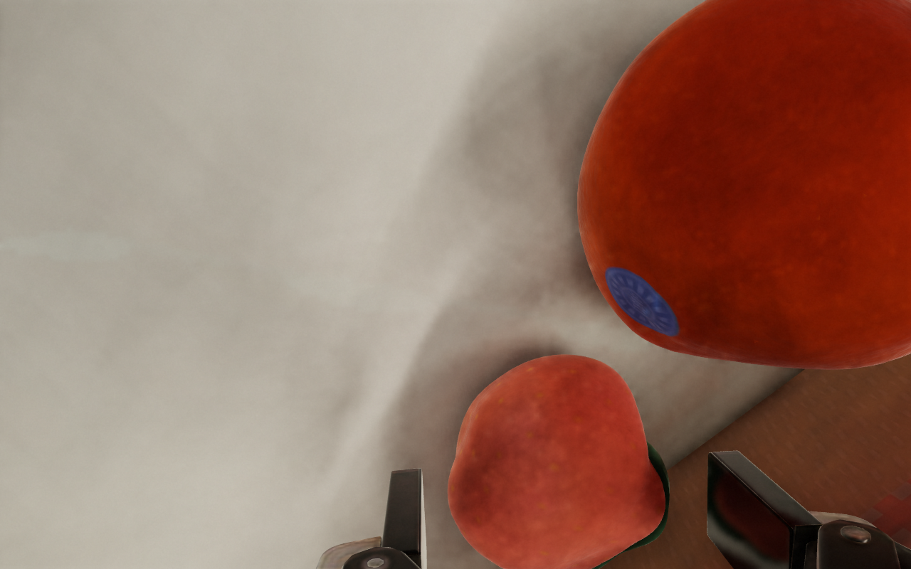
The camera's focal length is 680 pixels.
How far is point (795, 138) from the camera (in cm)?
10.8
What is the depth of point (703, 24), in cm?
12.7
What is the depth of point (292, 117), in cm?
14.5
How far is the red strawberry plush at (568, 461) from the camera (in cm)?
16.1
